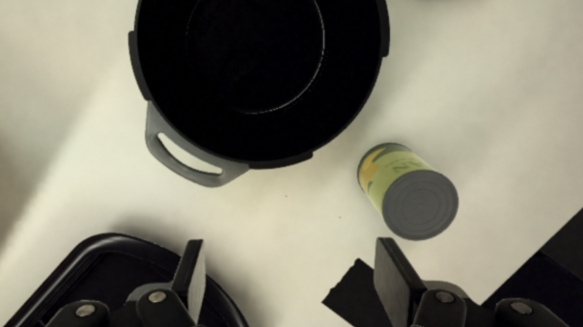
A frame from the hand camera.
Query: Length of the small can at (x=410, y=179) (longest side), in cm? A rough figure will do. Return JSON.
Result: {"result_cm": 7}
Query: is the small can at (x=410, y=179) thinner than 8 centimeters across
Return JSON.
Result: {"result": true}
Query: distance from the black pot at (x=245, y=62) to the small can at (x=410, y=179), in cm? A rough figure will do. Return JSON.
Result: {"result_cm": 12}
